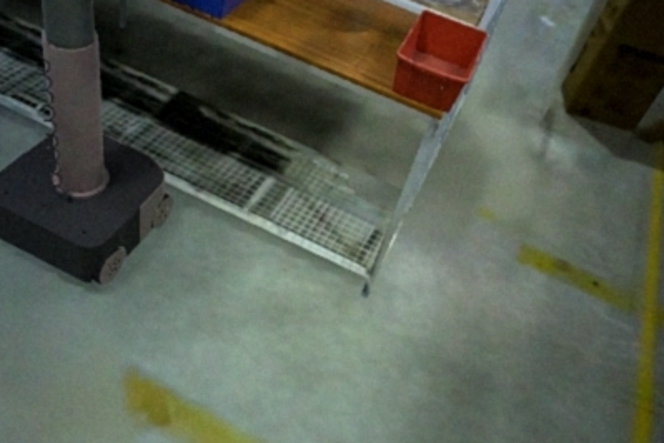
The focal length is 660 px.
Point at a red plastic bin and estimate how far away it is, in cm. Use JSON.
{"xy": [423, 67], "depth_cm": 183.2}
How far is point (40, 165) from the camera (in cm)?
236.5
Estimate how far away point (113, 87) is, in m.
2.959
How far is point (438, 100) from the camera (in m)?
1.918
